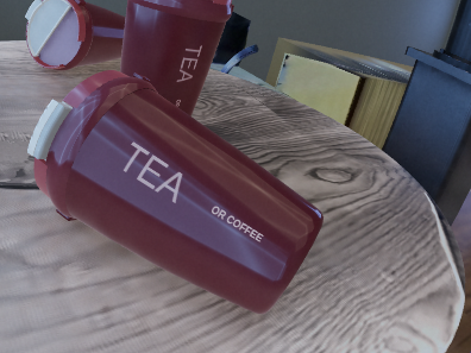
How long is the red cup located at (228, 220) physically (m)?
0.113 m.
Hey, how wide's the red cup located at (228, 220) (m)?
0.070 m.
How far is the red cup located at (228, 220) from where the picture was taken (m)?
0.186 m.
